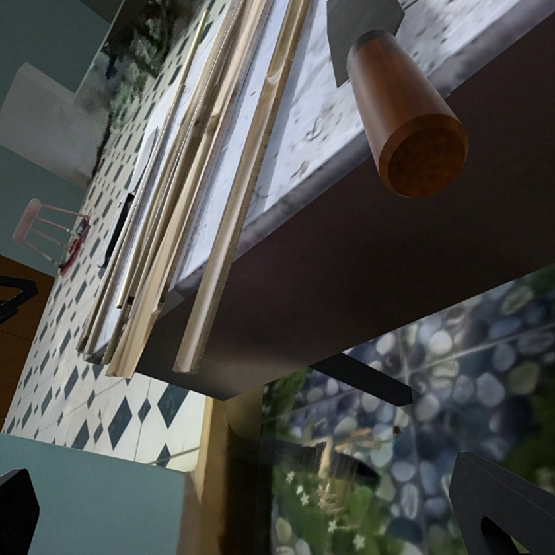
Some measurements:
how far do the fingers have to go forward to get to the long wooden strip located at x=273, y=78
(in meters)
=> 0.377 meters
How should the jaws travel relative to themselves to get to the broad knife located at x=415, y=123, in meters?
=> Right: 0.066 meters; up: 0.076 meters; forward: 0.104 meters
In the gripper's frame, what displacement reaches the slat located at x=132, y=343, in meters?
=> Left: 0.111 meters; down: 0.118 meters; forward: 0.305 meters
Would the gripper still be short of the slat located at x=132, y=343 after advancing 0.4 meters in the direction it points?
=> Nope
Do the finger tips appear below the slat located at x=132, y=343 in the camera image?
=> Yep
